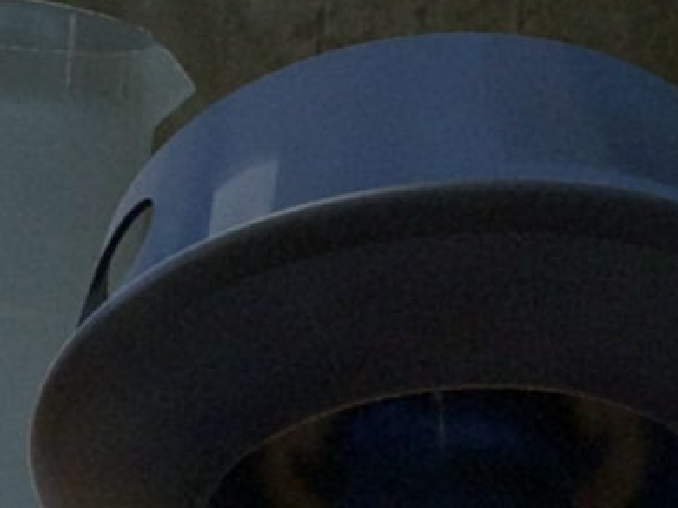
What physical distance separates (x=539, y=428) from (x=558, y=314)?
0.047m

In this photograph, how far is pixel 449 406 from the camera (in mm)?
162

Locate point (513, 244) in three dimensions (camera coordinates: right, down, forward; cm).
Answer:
(2.3, -0.1, 12.0)

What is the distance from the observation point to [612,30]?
0.595 meters

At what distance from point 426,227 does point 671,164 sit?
4.2 cm

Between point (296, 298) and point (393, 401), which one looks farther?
point (393, 401)

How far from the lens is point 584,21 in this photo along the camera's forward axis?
606mm

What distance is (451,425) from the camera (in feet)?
0.521

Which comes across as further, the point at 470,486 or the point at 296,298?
the point at 470,486

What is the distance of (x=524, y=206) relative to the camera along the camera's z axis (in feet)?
0.387

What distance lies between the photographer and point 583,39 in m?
0.606

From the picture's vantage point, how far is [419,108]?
137 millimetres

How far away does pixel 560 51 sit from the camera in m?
0.152

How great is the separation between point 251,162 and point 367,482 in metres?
0.061

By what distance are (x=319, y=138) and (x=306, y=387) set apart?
37mm

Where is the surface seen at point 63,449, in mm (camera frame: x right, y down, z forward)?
(-47, 33, 155)

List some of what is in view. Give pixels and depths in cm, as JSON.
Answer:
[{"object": "blue pitcher lid", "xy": [423, 223], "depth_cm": 11.9}]
